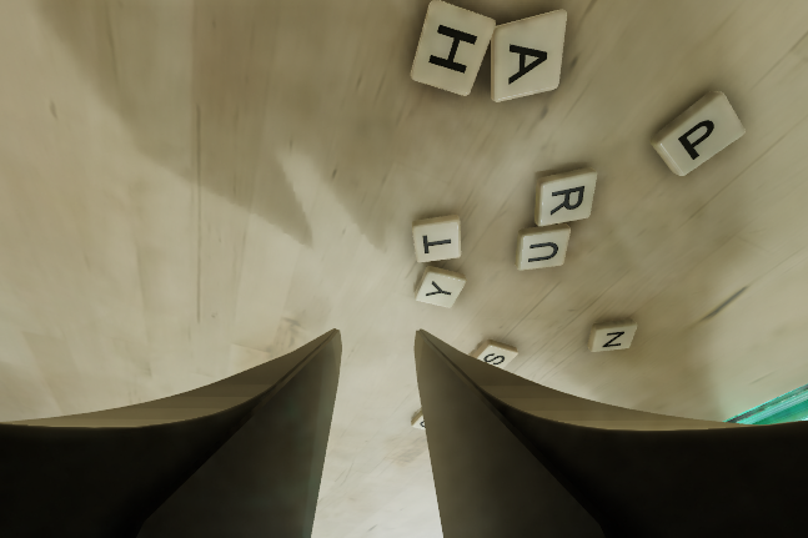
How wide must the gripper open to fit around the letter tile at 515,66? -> Just about 2.0 cm.
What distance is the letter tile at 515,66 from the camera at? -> It's about 8.9 cm away.
